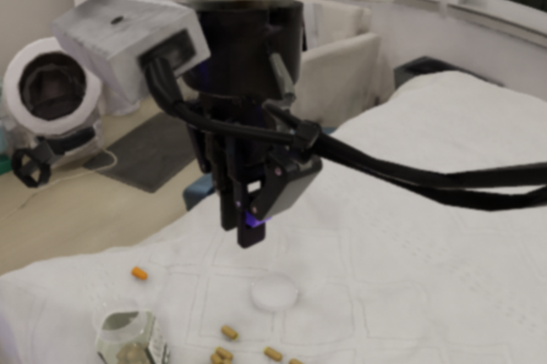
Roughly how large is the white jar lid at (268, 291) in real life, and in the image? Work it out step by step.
Actual size ~ 6.6 cm
Edge pixels: (252, 291), (297, 291)
Apparent size = 297 - 252 = 45 px
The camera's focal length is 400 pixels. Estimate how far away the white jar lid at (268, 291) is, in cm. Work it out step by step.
Depth = focal length * actual size / apparent size = 400 * 6.6 / 45 = 58.7 cm
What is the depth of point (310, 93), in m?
1.755
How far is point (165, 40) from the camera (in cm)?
12.8
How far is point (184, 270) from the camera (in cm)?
61.7
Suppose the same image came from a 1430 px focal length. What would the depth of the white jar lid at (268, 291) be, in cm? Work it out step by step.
Depth = focal length * actual size / apparent size = 1430 * 6.6 / 45 = 209.7 cm
